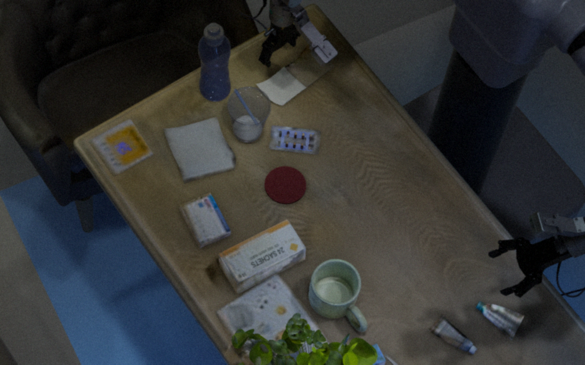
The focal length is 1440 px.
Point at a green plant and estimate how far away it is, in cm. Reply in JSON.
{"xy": [295, 328], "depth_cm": 271.2}
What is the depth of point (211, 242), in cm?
297.6
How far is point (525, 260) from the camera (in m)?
2.650
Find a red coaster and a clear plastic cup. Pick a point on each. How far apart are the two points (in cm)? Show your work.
Red coaster: pixel (284, 186), depth ~ 305.2 cm
Clear plastic cup: pixel (253, 132), depth ~ 304.6 cm
Difference across the image ~ 13.0 cm
Depth difference = 305.2 - 304.6 = 0.6 cm
Distance = sqrt(difference across the image**2 + depth difference**2) = sqrt(13.0**2 + 0.6**2) = 13.0 cm
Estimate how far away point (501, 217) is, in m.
3.557
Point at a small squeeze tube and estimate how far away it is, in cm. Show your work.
Pixel: (442, 323)
Edge pixels: (435, 322), (468, 351)
Size in the image = sqrt((468 - 435)**2 + (351 - 322)**2) = 44 px
Physical size ~ 9.1 cm
Distance = focal length * physical size / size in the image = 1440 * 9.1 / 44 = 297.8 cm
